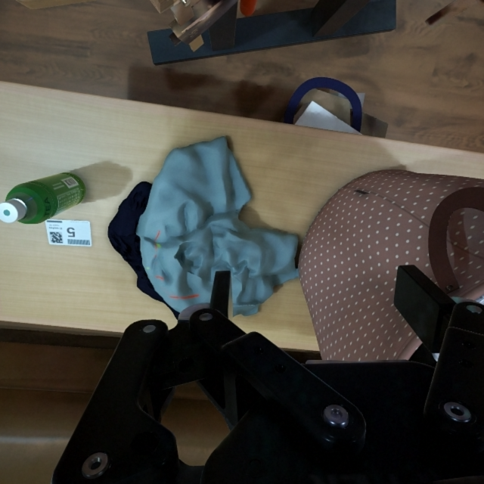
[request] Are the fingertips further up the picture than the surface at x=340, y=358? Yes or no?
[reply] Yes.
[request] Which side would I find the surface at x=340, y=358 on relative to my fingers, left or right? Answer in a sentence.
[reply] To bring the tool in line with the surface at x=340, y=358, nudge it right.
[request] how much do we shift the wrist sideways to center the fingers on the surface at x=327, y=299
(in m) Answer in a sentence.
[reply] To be in line with the surface at x=327, y=299, the fingertips should slide 0.112 meters to the right.
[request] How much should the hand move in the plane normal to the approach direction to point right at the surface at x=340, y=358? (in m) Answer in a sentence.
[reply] The sideways and vertical offset from the gripper's axis to the surface at x=340, y=358 is 0.107 meters to the right and 0.253 meters down.
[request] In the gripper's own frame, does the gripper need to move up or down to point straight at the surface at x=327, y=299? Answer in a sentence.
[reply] In the gripper's own frame, the vertical direction toward the surface at x=327, y=299 is down.
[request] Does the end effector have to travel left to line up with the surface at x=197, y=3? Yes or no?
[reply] Yes.
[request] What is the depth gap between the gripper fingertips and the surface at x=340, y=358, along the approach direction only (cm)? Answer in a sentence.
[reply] Projected onto the approach axis, the distance from the fingertips to the surface at x=340, y=358 comes to 25.4 centimeters.
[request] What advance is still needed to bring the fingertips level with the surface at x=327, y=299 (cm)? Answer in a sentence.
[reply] The along-axis distance from the fingertips to the surface at x=327, y=299 works out to 36.9 centimeters.
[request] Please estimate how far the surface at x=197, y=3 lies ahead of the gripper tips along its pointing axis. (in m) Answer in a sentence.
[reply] Along the gripper's pointing direction, the surface at x=197, y=3 lies ahead of the fingertips by 0.285 meters.
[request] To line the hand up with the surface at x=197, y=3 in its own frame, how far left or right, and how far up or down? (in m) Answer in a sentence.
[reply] In gripper coordinates, pointing the fingers straight at the surface at x=197, y=3 calls for a shift of 0.084 meters to the left and 0.191 meters up.
